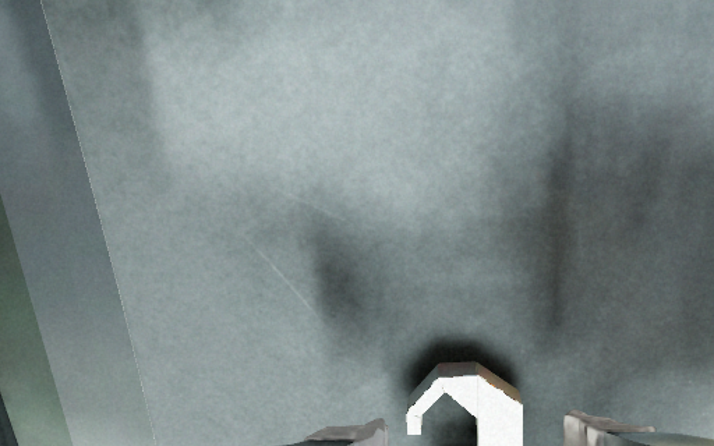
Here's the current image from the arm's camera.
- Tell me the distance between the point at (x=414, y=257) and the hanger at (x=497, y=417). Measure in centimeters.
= 5.6
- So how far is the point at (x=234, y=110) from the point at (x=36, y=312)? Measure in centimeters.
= 9.5
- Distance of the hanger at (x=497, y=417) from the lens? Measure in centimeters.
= 12.3
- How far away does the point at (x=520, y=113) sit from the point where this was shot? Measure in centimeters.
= 10.8
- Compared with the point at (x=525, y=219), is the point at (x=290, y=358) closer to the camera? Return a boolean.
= False
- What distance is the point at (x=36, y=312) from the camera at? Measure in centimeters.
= 16.9
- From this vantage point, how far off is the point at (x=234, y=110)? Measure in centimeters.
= 13.2
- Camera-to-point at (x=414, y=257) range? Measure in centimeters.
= 12.8
